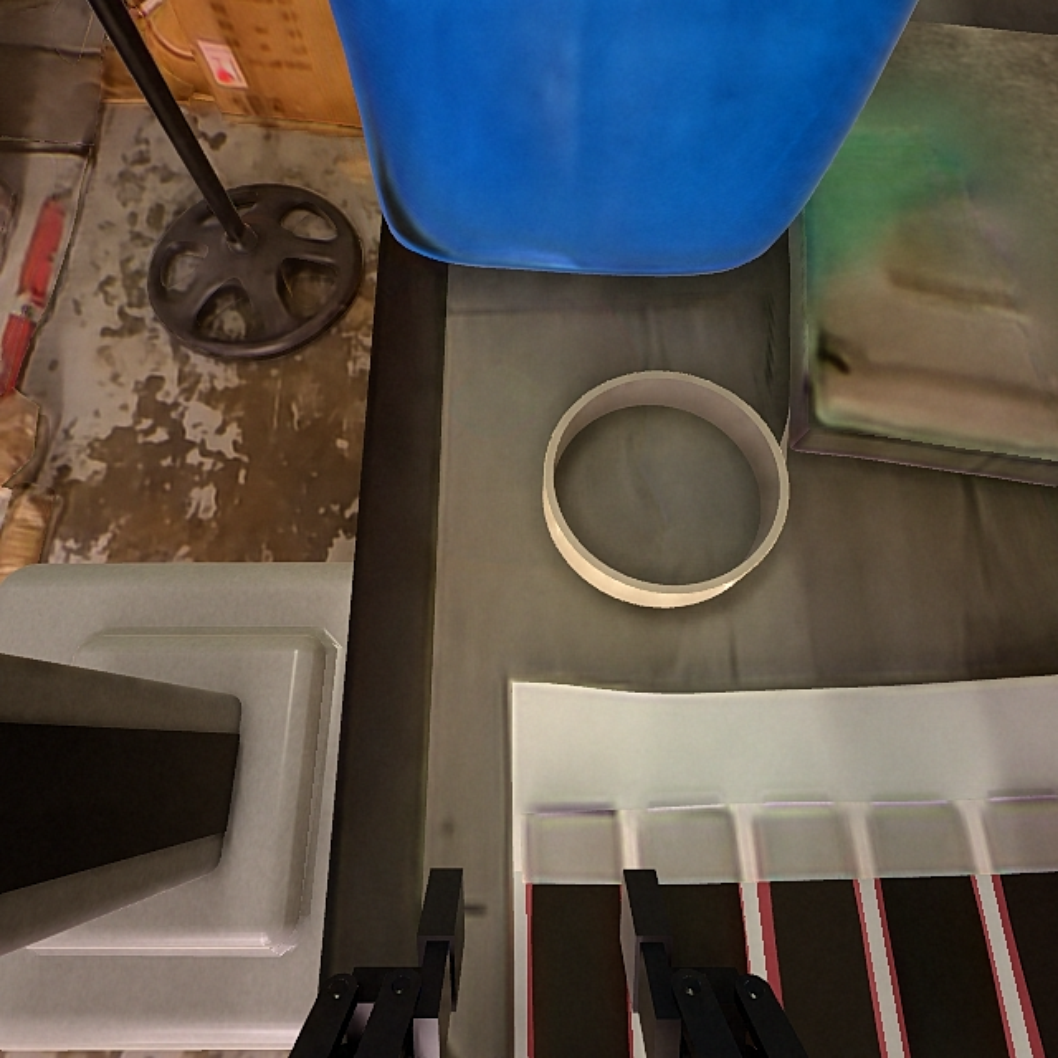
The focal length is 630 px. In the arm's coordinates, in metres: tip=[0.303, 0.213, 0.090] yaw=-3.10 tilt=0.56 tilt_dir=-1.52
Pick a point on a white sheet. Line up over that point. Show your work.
White sheet: at (612, 759)
Going straight down, the gripper lands at: (539, 861)
Error right in the picture ≈ 0.023 m
Error up in the picture ≈ 0.028 m
Picture right, in the arm's axes = (cos(yaw), sin(yaw)) = (cos(-3.10), sin(-3.10)) = (-0.999, -0.042)
Picture up, in the arm's axes = (-sin(yaw), cos(yaw)) = (0.042, -0.999)
Move = error right × picture right + error up × picture up = 0.023 × (-0.999, -0.042) + 0.028 × (0.042, -0.999) = (-0.022, -0.029) m
New position = tip + move = (0.303, 0.213) + (-0.022, -0.029) = (0.281, 0.184) m
Length of the move = √((-0.022)² + (-0.029)²) = 0.036 m
Lined up already (within 0.02 m)? 0.036 ≥ 0.02, so no
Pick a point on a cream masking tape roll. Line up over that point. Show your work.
Cream masking tape roll: at (579, 415)
Going straight down, the gripper lands at: (539, 861)
Error right in the picture ≈ 0.015 m
Error up in the picture ≈ 0.145 m
Picture right, in the arm's axes = (cos(yaw), sin(yaw)) = (cos(-3.10), sin(-3.10)) = (-0.999, -0.042)
Picture up, in the arm's axes = (-sin(yaw), cos(yaw)) = (0.042, -0.999)
Move = error right × picture right + error up × picture up = 0.015 × (-0.999, -0.042) + 0.145 × (0.042, -0.999) = (-0.009, -0.145) m
New position = tip + move = (0.303, 0.213) + (-0.009, -0.145) = (0.294, 0.068) m
Length of the move = √((-0.009)² + (-0.145)²) = 0.145 m
Lined up already (within 0.02 m)? 0.145 ≥ 0.02, so no
